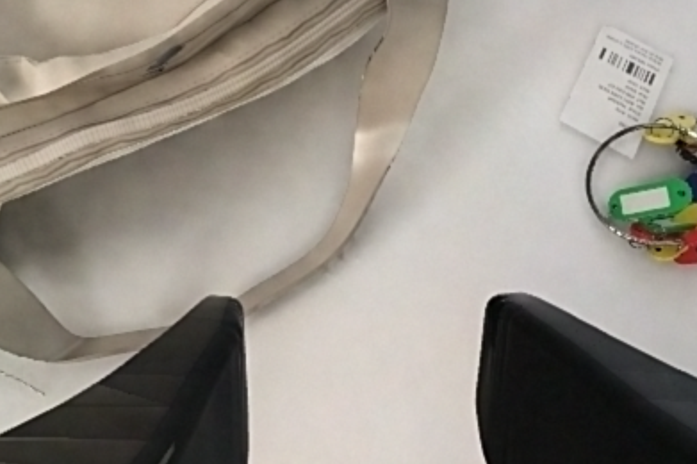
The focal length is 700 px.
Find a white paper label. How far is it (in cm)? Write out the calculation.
Location: (635, 72)
Endpoints: (581, 73), (654, 107)
Apparent span = √((654 - 581)² + (107 - 73)²) = 81 px
Real span ≈ 5.4 cm
Distance from the camera = focal length · real span / apparent span = 700 · 5.4 / 81 = 46.7 cm
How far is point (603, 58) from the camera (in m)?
0.483
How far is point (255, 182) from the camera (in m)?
0.424
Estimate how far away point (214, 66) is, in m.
0.283
